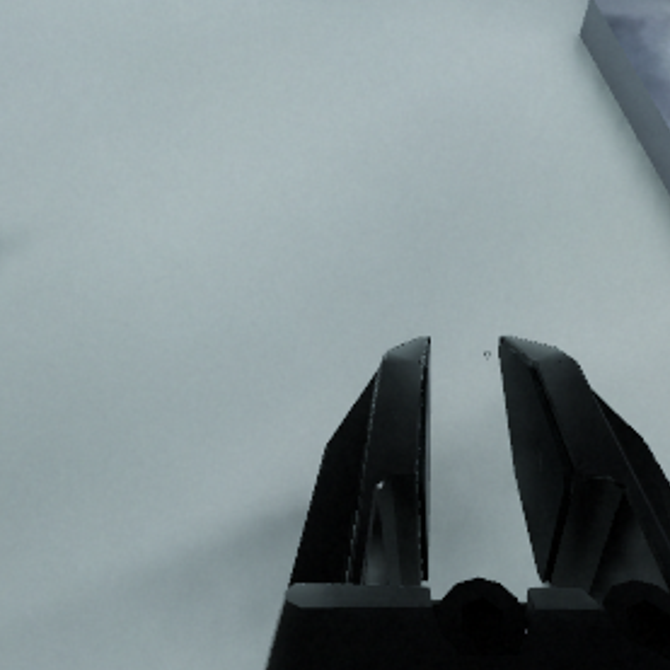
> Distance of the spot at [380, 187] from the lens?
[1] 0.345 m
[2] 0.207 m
2
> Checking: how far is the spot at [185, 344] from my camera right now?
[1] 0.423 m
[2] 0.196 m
2
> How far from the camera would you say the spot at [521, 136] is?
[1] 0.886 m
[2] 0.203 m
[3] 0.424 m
2
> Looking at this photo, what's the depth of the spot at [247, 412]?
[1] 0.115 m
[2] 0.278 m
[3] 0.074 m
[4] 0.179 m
4
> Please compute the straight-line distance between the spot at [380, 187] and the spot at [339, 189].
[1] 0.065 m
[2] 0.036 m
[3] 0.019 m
3
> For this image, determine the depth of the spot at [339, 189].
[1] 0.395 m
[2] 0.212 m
2
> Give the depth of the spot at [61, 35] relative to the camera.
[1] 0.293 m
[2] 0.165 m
1
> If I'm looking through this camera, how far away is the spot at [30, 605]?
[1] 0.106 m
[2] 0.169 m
2
